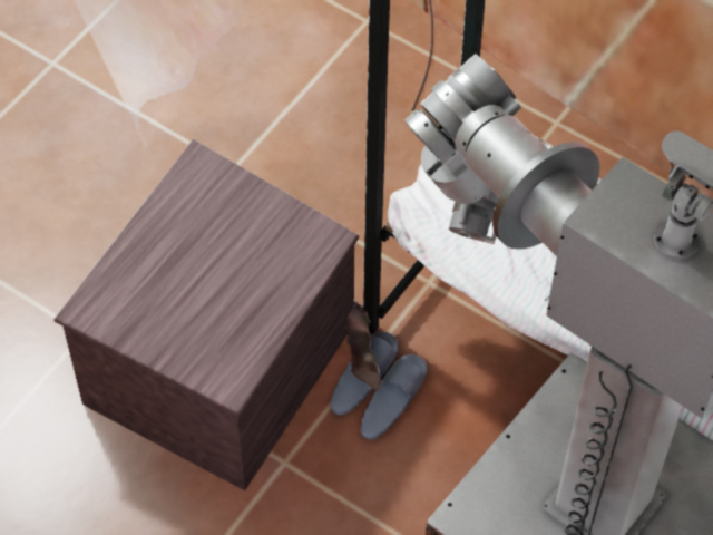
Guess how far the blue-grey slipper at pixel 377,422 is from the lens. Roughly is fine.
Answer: 4.3 m
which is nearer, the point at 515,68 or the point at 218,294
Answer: The point at 218,294
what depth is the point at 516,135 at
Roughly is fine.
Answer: 3.1 m
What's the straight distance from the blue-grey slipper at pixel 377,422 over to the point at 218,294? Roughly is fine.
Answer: 0.5 m
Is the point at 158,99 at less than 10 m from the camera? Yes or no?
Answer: Yes
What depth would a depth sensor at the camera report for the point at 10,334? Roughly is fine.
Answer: 4.4 m
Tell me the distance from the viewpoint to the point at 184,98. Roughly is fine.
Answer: 4.8 m
